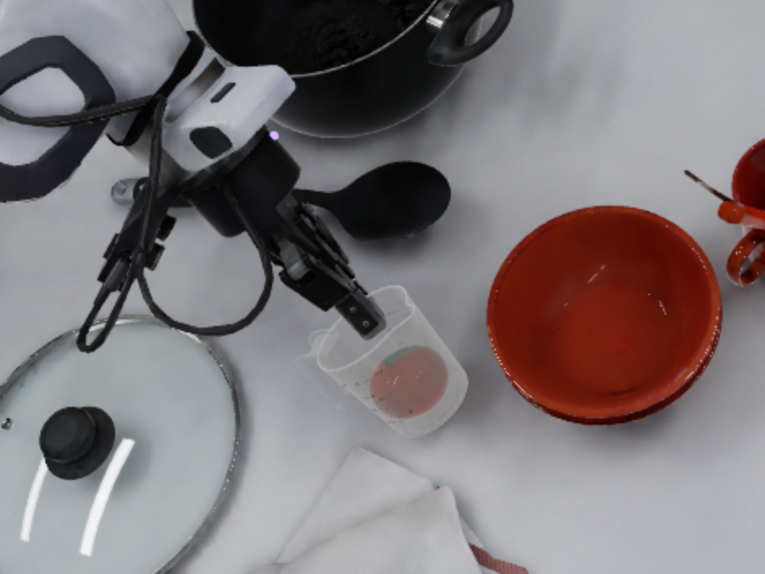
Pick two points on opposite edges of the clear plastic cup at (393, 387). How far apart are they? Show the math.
True size ≈ 10.8 cm
Edges: (341, 316), (426, 432)
Size in the image = sqrt((426 - 341)^2 + (432 - 316)^2) = 144 px
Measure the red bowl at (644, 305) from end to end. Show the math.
True size ≈ 16.2 cm
Edges: (486, 312), (719, 312)
Size in the image = 719 - 486 = 233 px
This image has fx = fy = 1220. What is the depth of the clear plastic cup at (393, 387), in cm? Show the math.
Depth = focal length * true size / size in the image = 1220 * 10.8 / 144 = 91.5 cm
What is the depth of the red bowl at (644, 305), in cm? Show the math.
Depth = focal length * true size / size in the image = 1220 * 16.2 / 233 = 84.8 cm
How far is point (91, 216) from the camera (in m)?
1.111
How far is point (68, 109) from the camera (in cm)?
76.3
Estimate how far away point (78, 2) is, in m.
0.772
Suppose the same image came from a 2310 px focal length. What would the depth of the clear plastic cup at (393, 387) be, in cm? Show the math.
Depth = focal length * true size / size in the image = 2310 * 10.8 / 144 = 173.2 cm
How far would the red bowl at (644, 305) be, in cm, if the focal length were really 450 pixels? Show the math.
Depth = focal length * true size / size in the image = 450 * 16.2 / 233 = 31.3 cm
